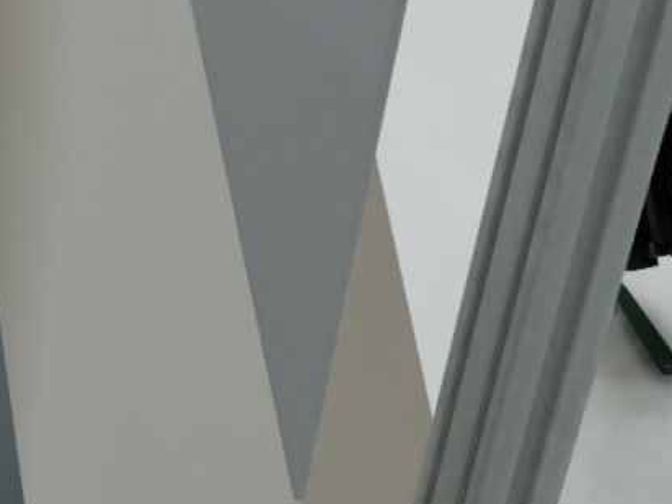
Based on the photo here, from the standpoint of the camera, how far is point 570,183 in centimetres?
106.5

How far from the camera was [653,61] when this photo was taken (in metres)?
1.034

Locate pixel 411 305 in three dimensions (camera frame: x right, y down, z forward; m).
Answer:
(0.049, 0.035, 2.223)

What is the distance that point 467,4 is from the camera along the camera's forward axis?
245.1 centimetres

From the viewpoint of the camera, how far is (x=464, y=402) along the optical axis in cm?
118.0

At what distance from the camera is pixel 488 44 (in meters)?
2.421

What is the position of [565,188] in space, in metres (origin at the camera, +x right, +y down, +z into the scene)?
(0.071, -0.020, 1.066)

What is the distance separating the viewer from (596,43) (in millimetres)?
1026

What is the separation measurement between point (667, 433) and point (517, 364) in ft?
3.503

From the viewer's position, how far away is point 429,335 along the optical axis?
7.238 ft

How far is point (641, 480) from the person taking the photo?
84.35 inches

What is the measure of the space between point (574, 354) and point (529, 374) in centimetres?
1.6

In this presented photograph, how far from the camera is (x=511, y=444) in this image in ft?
3.767

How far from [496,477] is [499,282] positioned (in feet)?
0.231

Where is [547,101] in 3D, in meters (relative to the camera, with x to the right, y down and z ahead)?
(0.066, -0.047, 1.075)
